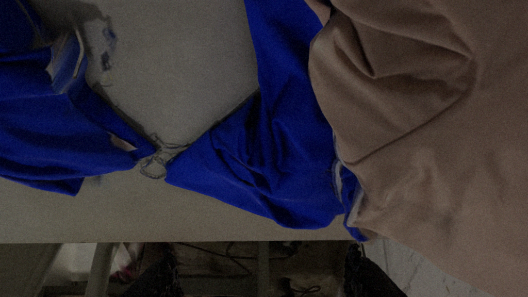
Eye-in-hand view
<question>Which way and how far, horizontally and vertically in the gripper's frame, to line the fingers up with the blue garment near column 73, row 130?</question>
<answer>Left 145 mm; down 90 mm</answer>
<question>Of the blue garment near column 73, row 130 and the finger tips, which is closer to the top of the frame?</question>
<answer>The blue garment near column 73, row 130</answer>
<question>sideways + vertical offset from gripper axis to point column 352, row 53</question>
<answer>Right 38 mm; up 21 mm</answer>
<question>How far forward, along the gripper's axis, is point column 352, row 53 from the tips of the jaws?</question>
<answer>108 mm</answer>
